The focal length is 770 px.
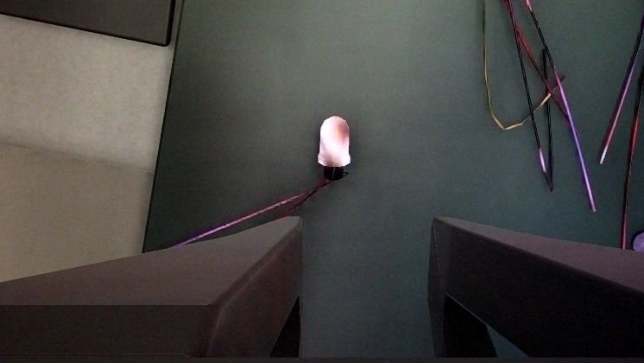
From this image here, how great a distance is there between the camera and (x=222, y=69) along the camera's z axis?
162mm

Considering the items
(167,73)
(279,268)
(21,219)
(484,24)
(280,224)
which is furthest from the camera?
(21,219)

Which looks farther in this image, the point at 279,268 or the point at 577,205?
the point at 577,205

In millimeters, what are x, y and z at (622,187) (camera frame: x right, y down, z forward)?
(67, 1, 173)

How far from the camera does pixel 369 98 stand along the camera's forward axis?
16.5 centimetres

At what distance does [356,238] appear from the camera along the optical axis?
7.03 inches

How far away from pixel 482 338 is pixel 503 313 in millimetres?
29

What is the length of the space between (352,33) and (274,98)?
0.071 ft

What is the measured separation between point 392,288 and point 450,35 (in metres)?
0.061

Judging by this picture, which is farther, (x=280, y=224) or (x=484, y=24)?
(x=484, y=24)

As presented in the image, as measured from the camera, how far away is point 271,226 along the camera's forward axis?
0.324 ft

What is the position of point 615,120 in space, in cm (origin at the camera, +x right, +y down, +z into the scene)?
(6.3, -1.3, 16.5)

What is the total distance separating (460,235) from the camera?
0.314 feet

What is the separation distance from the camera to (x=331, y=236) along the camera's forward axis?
178 millimetres

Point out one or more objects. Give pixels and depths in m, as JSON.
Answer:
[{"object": "led lamp", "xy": [337, 143], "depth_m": 0.161}]

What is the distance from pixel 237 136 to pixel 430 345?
7.1 centimetres

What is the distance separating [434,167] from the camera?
171 millimetres

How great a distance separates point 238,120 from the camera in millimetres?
167
